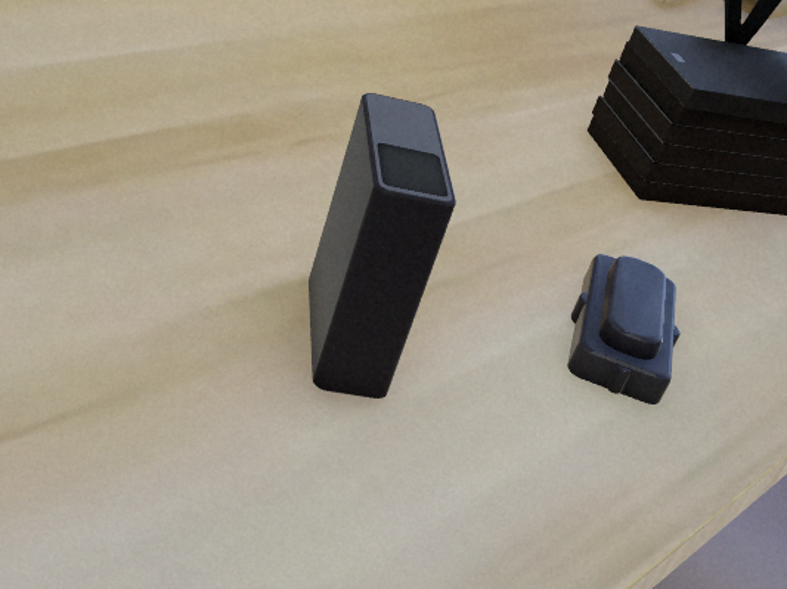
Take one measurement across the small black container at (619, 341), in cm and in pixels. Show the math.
True span ≈ 5.5 cm
Edges: (572, 309), (676, 341)
Apparent span = sqrt((676 - 572)^2 + (341 - 309)^2) = 109 px
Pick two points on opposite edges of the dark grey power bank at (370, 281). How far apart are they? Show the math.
True span ≈ 13.2 cm
Edges: (338, 392), (422, 103)
Apparent span = sqrt((422 - 338)^2 + (392 - 103)^2) = 301 px
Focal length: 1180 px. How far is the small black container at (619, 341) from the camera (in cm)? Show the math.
Depth = focal length * true span / apparent span = 1180 * 5.5 / 109 = 59.5 cm
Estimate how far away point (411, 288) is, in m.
0.481
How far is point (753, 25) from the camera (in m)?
0.799
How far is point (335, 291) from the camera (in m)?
0.494
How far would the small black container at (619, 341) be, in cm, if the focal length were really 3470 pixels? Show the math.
Depth = focal length * true span / apparent span = 3470 * 5.5 / 109 = 175.1 cm
